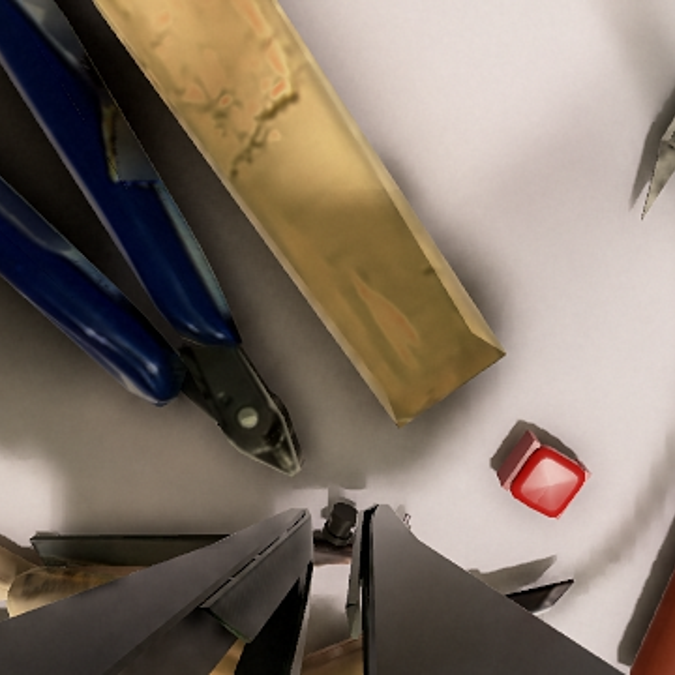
**Question:** tool tip to the blue handled cutting pliers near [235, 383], distance please
A) 81 mm
B) 44 mm
**Answer:** B) 44 mm

**Question:** How far must the jaws travel forward to reach the level of the red block near [544, 467]?
**Answer:** 11 mm

**Question:** gripper axis vs the red block near [544, 467]: inside 30 mm?
A) No
B) Yes
**Answer:** A) No

**Question:** Hey, is the spot at pixel [72, 109] within 300 mm of your fingertips right now?
A) Yes
B) No
**Answer:** A) Yes

**Question:** To get my fingers lined up with the spot at pixel [177, 359], which way and how far do I move sideways?
A) 40 mm to the left
B) 40 mm to the right
**Answer:** A) 40 mm to the left

**Question:** What's the camera's distance to the spot at pixel [177, 359]?
A) 118 mm
B) 188 mm
**Answer:** A) 118 mm

